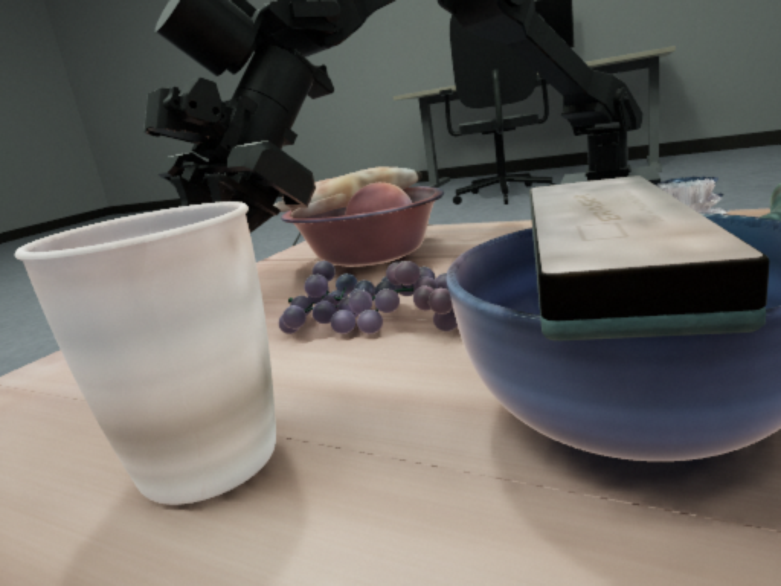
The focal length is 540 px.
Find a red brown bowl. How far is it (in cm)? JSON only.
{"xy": [365, 247], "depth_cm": 50.9}
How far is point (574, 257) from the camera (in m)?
0.150
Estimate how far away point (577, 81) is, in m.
0.729
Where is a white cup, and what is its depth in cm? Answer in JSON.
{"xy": [125, 324], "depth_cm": 18.3}
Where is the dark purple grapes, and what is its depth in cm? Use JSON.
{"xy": [418, 278], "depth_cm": 35.8}
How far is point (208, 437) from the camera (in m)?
0.207
